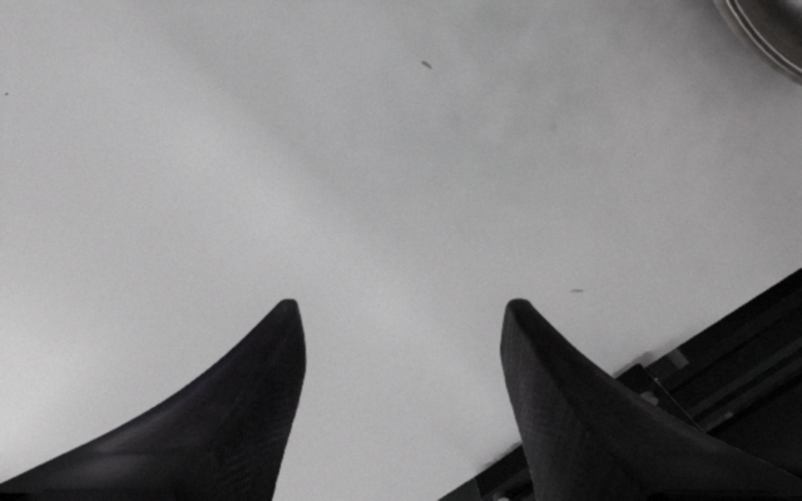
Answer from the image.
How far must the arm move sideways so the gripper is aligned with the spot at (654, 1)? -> Just about 96 mm right.
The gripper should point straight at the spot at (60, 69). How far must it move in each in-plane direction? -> About 118 mm left and 63 mm up.
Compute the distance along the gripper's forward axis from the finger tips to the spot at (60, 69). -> About 61 mm.
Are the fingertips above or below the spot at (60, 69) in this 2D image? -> The fingertips appear below the spot at (60, 69) in the 2D image.
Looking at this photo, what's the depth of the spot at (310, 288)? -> 203 mm, roughly.
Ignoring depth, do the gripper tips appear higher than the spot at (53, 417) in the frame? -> Yes.
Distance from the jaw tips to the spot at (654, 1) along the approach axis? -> 90 mm in the pointing direction.
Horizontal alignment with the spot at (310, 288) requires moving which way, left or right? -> For the spot at (310, 288), it's left.
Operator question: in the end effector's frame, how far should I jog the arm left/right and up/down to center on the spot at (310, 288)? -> Shift 43 mm left and 33 mm down.
